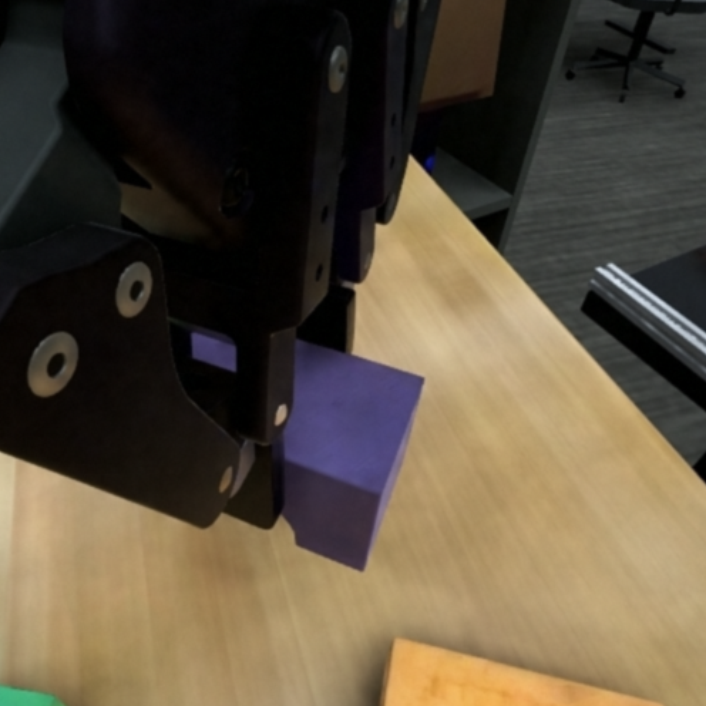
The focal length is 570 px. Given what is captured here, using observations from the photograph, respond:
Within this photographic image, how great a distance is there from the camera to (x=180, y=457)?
0.067 metres

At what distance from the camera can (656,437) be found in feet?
0.830

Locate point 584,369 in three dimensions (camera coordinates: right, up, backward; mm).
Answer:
(111, -8, -279)

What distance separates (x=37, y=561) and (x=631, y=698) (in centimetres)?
18.9

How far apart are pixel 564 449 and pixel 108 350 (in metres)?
0.229

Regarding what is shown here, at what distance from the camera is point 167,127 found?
0.167 ft

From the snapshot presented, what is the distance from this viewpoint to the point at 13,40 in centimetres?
4.9

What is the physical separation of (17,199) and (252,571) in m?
0.178

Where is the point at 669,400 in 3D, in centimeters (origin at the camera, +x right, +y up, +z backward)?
(87.8, -13.2, -162.9)

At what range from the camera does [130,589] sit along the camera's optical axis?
7.45 inches

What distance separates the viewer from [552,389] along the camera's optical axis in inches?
10.56

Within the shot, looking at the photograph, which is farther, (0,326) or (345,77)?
(345,77)

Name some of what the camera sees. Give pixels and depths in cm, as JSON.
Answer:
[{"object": "purple block", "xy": [357, 443], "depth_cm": 12.7}]

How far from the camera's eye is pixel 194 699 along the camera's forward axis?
6.66 inches

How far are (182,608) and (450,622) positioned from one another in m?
0.089

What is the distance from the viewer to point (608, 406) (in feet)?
0.864

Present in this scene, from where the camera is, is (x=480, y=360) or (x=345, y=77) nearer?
(x=345, y=77)

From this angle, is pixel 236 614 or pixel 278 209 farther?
pixel 236 614
